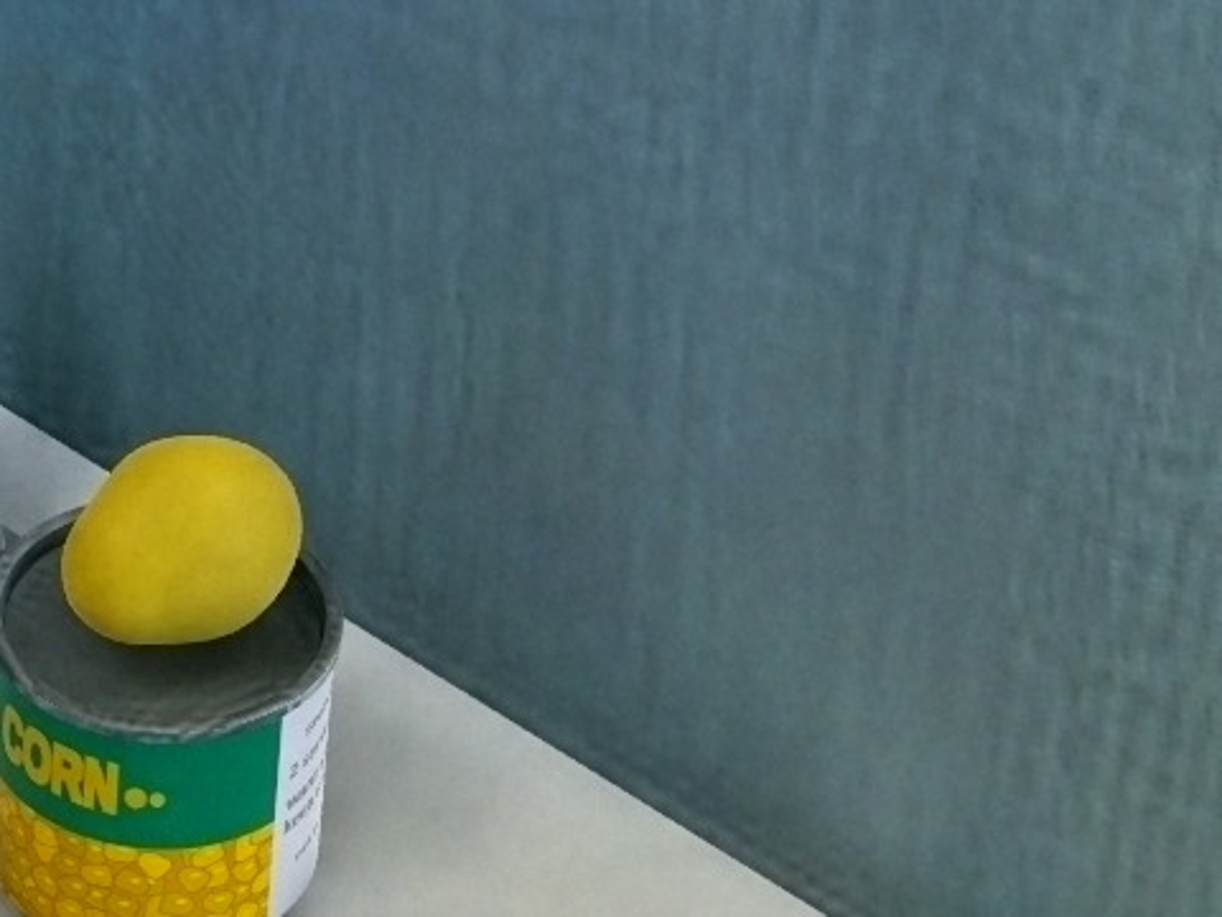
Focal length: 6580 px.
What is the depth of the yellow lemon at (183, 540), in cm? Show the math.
Actual span ≈ 4.2 cm
Edge pixels: (66, 540), (299, 540)
Apparent span = 299 - 66 = 233 px
Depth = focal length × actual span / apparent span = 6580 × 4.2 / 233 = 118.6 cm
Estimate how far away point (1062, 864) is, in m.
1.18
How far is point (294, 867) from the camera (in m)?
1.21
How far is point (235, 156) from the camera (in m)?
1.24
